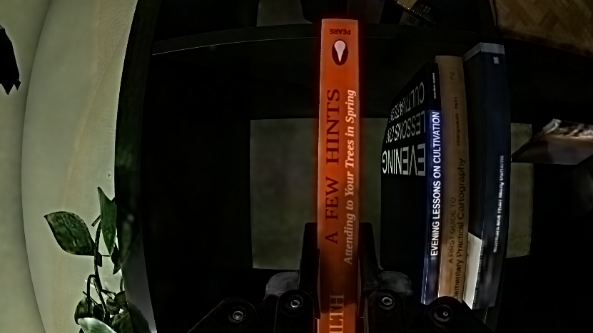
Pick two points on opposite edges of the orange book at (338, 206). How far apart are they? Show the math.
Physical size ≈ 1.6 cm
Edges: (317, 206), (358, 206)
Size in the image = 358 − 317 = 41 px
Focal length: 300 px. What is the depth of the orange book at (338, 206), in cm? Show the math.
Distance from the camera = focal length × physical size / size in the image = 300 × 1.6 / 41 = 11.7 cm
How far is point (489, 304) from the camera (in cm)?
22.3
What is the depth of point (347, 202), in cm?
11.3
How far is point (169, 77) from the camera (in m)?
0.290
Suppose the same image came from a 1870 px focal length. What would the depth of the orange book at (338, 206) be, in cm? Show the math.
Distance from the camera = focal length × physical size / size in the image = 1870 × 1.6 / 41 = 73.0 cm
